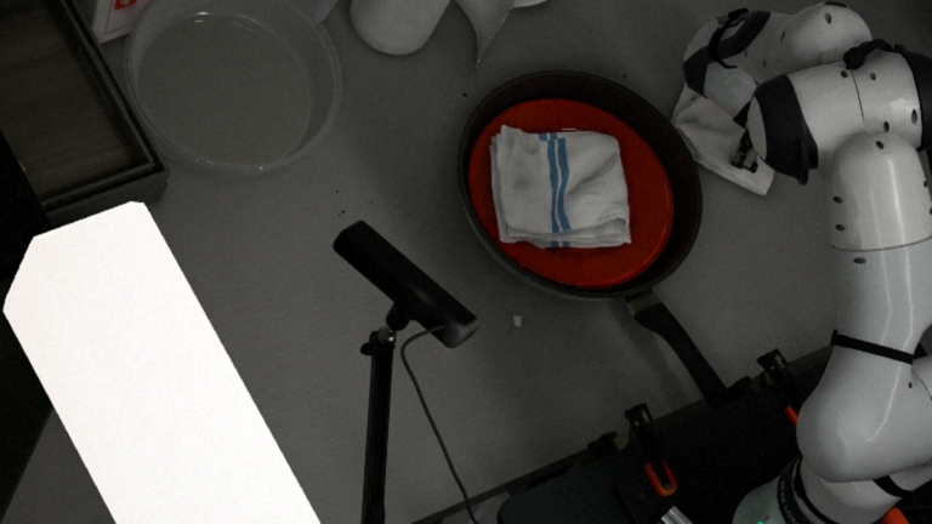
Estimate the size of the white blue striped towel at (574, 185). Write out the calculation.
True size ≈ 16.6 cm
Edges: (491, 187), (626, 184)
Size in pixels = √((626 - 491)² + (187 - 184)²) = 135 px
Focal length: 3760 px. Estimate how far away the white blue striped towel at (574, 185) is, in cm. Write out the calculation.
Distance from the camera = focal length · true size / size in pixels = 3760 · 16.6 / 135 = 462.3 cm
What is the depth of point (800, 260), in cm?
466.1
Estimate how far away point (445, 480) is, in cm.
437.3
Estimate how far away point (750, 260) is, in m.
4.64
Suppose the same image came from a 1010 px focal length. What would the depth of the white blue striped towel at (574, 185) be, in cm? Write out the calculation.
Distance from the camera = focal length · true size / size in pixels = 1010 · 16.6 / 135 = 124.2 cm
